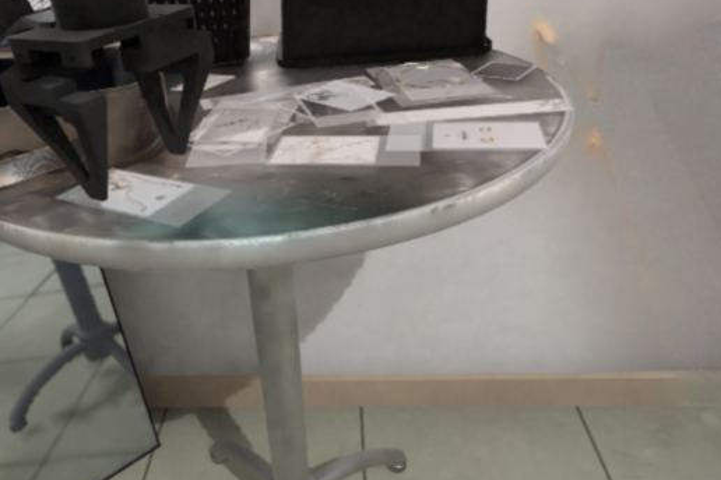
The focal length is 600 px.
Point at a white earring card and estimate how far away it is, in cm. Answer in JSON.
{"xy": [443, 131], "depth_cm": 49.1}
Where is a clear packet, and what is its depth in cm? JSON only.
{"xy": [418, 87], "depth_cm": 57.5}
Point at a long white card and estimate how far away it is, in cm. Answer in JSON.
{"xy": [419, 115], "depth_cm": 52.8}
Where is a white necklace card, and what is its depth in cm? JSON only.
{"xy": [126, 196], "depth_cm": 43.7}
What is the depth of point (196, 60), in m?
0.403
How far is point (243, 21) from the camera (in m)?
0.711
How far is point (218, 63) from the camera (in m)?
0.738
